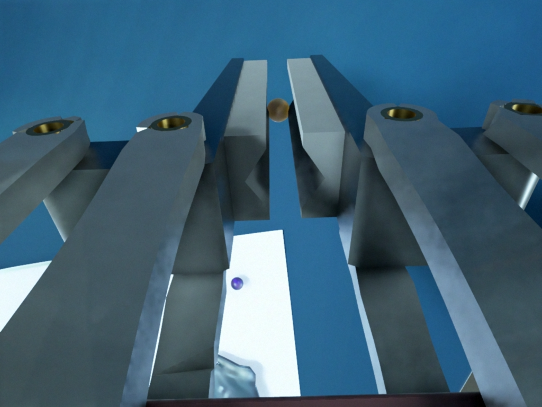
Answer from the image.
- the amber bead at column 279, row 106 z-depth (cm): 11.5
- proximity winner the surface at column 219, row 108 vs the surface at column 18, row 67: surface at column 219, row 108
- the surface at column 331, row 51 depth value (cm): 17.1
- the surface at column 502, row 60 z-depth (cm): 17.3
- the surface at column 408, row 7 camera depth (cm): 16.5
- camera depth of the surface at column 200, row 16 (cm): 16.8
